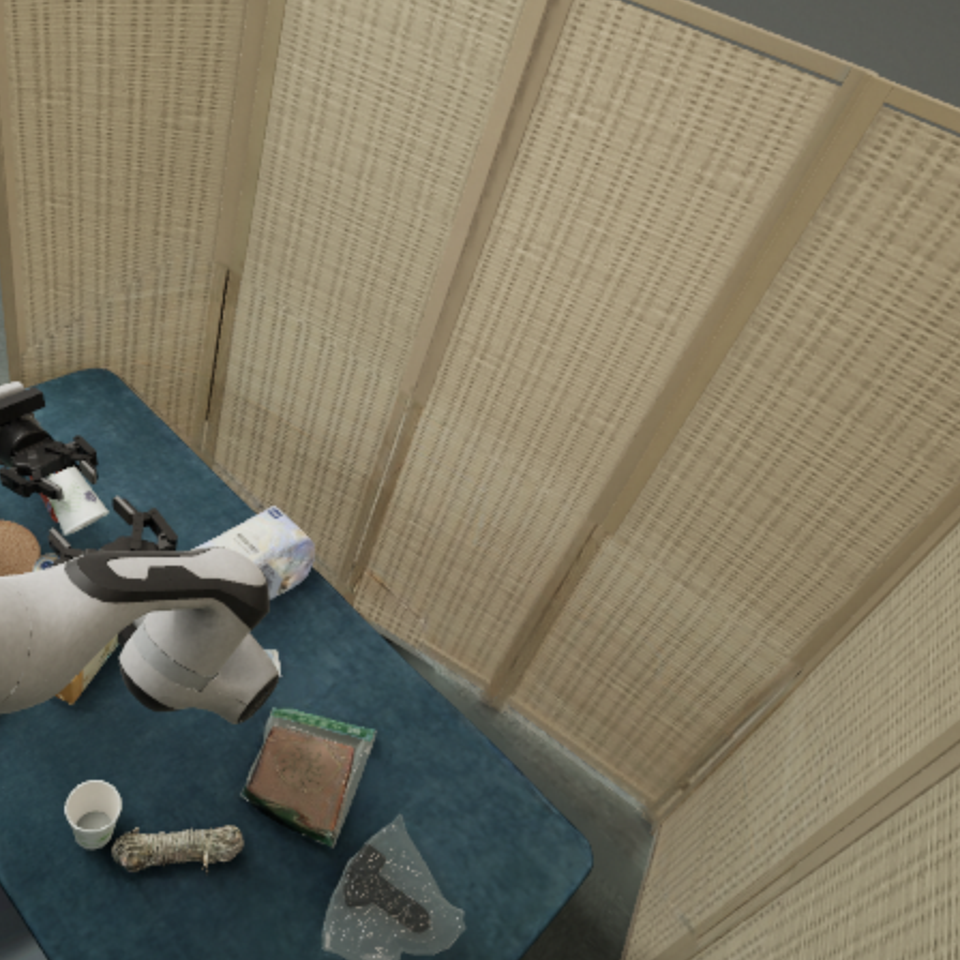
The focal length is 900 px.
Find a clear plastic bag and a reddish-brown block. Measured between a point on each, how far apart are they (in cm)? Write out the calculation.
Clear plastic bag: at (371, 926), depth ≈ 123.7 cm
Reddish-brown block: at (301, 757), depth ≈ 138.9 cm
Difference in the image plane ≈ 21.3 cm
Depth difference = 138.9 - 123.7 = 15.2 cm
Total distance = sqrt(difference in the image plane^2 + depth difference^2) = sqrt(21.3^2 + 15.2^2) = 26.2 cm
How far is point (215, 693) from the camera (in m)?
0.944
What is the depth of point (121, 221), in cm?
177.3
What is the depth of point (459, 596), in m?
2.280
